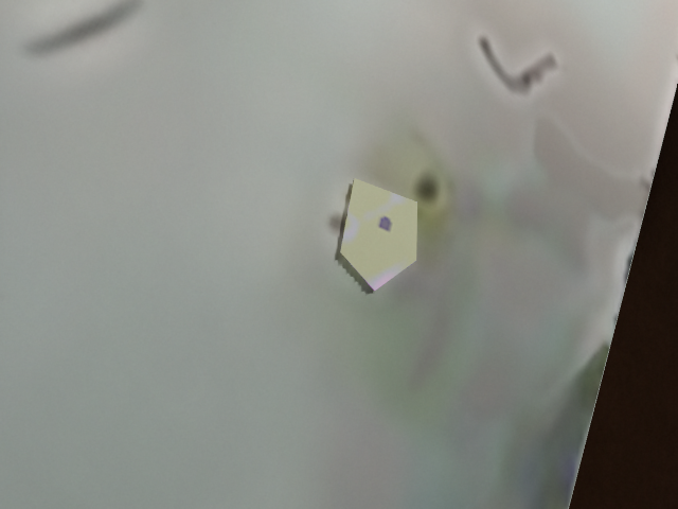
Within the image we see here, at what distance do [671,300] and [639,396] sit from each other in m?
0.42

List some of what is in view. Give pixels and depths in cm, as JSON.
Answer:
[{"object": "small yellow scrap", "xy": [387, 238], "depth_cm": 10.2}]

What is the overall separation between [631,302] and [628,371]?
0.787ft

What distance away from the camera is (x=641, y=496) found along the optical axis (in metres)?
1.25

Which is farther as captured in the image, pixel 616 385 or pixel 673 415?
pixel 673 415

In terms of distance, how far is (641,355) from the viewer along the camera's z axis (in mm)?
1355

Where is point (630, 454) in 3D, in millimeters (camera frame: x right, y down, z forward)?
(945, 647, 1260)

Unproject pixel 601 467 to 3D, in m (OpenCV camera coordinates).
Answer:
(0.805, 0.652, 1.194)

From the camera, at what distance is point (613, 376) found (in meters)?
1.28

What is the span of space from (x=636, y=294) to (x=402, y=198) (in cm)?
166.5

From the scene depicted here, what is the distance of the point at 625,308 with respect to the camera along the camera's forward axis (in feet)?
4.44

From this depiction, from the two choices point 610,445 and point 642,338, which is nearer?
point 610,445

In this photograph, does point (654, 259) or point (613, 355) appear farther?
point (654, 259)

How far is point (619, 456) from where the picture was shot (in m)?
1.24

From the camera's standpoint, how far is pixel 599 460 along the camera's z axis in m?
1.19

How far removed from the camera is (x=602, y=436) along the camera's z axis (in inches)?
47.83

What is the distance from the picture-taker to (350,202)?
0.325ft

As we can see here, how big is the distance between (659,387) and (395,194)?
1.76 m
